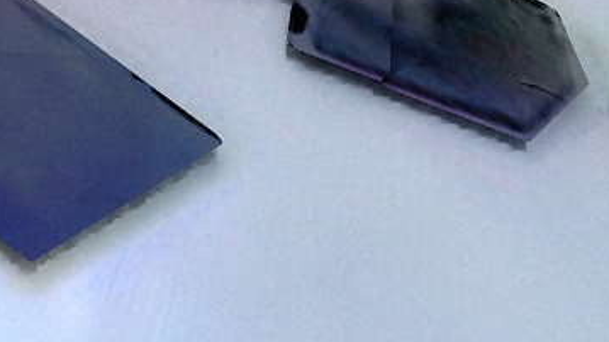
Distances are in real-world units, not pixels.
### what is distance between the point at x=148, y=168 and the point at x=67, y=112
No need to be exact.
3 centimetres

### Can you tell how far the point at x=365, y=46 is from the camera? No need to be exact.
30 centimetres

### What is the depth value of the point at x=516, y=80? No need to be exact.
29 centimetres

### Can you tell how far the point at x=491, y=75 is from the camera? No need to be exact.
29 centimetres

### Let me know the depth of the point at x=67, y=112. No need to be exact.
27 centimetres

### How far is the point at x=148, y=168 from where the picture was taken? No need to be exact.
26 centimetres

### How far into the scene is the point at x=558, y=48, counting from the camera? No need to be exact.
31 centimetres

